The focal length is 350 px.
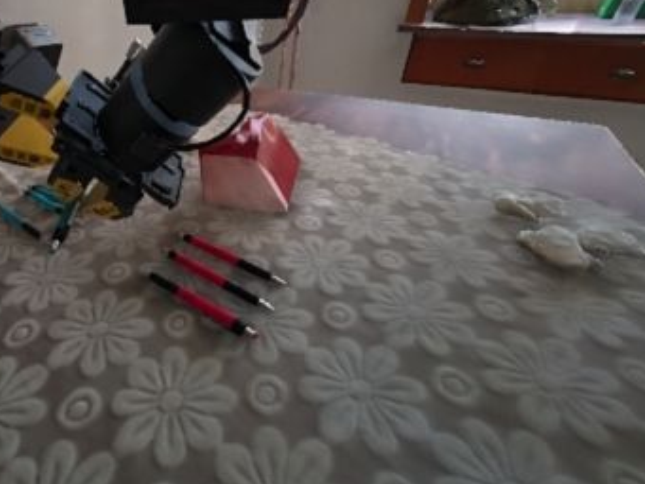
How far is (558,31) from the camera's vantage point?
5.255 feet

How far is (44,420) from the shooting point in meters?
0.192

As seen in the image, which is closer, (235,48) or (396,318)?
(235,48)

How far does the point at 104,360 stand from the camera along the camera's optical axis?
0.238 metres

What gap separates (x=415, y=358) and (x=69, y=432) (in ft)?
0.871

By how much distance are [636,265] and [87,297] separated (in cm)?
54.2

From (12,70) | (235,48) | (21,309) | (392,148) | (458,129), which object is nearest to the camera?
(235,48)

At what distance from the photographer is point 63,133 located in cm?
19.3

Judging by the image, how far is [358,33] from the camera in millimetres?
1682

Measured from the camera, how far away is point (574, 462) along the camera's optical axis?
274mm

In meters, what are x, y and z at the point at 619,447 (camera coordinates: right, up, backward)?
(0.174, -0.135, -0.292)

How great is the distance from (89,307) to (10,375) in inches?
3.27

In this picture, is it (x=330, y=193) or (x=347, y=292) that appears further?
(x=330, y=193)

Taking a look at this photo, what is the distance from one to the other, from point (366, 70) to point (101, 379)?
1.780m

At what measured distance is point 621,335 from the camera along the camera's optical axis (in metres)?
0.379

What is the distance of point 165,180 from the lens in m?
0.254

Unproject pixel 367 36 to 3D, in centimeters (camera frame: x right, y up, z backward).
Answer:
(12.3, 85.5, -168.6)
